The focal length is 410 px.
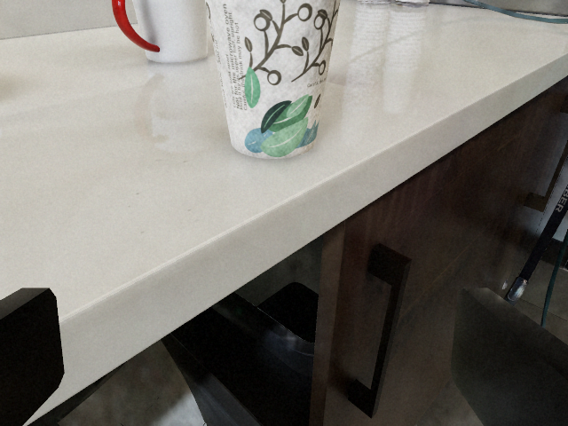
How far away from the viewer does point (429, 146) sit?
0.337 metres

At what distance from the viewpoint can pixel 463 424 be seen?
1.014 meters

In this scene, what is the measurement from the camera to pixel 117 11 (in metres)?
0.413

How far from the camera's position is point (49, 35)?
2.027 feet

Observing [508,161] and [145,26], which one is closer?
[145,26]

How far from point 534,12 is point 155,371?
988 mm

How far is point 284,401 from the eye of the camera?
2.190 ft

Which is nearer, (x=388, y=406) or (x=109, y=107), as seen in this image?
(x=109, y=107)

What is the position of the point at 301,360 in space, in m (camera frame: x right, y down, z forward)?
(0.022, 0.191, 0.536)

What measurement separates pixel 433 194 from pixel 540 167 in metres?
0.523

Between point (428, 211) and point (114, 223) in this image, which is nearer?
point (114, 223)

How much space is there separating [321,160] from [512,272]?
3.377ft

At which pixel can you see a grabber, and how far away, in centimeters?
(524,283), 98.7 centimeters

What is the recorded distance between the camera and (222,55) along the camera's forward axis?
0.240 meters

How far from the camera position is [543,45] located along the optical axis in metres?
0.589

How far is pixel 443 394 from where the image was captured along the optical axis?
1082 mm

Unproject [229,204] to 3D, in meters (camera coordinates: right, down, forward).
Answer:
(-0.029, -0.004, 0.221)

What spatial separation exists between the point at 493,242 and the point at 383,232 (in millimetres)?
469
